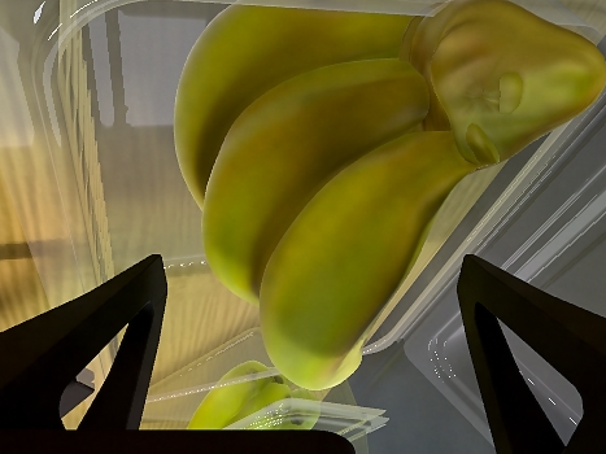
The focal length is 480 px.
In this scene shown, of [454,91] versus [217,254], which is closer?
[454,91]

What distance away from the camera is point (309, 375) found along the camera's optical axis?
139mm

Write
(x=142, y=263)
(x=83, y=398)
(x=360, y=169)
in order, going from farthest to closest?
(x=83, y=398) → (x=142, y=263) → (x=360, y=169)

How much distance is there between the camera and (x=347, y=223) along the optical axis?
10.0cm

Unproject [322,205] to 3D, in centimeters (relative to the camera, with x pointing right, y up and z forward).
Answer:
(0.4, 0.5, 10.4)

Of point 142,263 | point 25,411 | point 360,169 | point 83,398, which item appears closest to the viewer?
point 25,411

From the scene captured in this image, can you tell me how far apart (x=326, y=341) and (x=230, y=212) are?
0.132ft

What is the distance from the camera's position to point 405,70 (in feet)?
0.319

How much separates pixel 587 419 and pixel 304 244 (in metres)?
0.062

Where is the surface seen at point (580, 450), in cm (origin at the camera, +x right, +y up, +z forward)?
(5.0, -4.1, 8.7)

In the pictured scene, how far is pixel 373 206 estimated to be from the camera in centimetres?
9.9

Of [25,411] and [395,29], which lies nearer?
[25,411]

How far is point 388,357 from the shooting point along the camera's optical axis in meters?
0.444

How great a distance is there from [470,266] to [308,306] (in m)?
0.052

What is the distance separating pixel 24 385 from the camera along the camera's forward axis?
7.5cm

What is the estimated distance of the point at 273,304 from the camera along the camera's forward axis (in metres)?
0.124

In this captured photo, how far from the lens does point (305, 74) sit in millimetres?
109

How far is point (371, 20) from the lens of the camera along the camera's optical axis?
0.342 feet

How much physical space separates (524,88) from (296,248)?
0.056 m

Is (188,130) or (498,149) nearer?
(498,149)

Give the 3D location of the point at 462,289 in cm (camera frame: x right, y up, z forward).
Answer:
(4.7, -1.9, 14.2)
